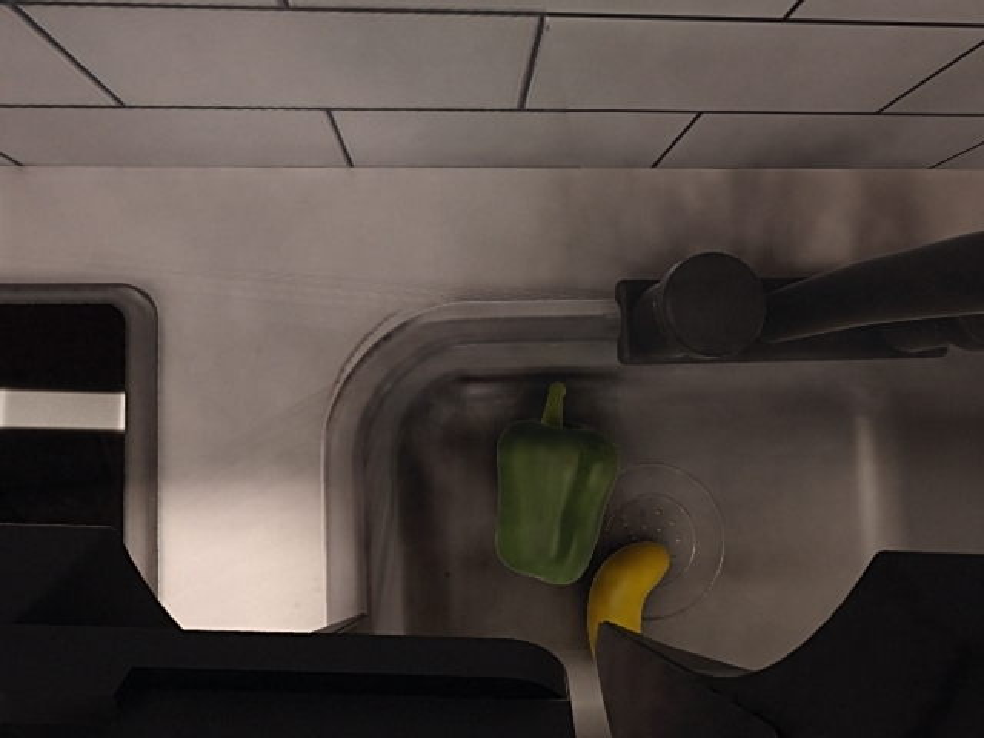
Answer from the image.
Looking down from my wrist, is the yellow banana off to my left? Return a boolean.
false
Robot: what's my move to the surface at column 335, row 43 in my own frame, on all axes? Use cm.
3.1 left, 14.0 up, 2.9 forward
What's the left-right, up-down, front-back correction to get the jaws on the surface at column 811, row 412? Use cm.
14.1 right, 0.5 up, 11.0 forward
Side offset from my fingertips to the green bell pepper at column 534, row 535? Use cm.
1.6 right
Which way to the surface at column 981, row 521 from the tool tip, left or right?
right
What's the approach distance from the fingertips to the yellow banana? Use cm. Digits only.
5.2
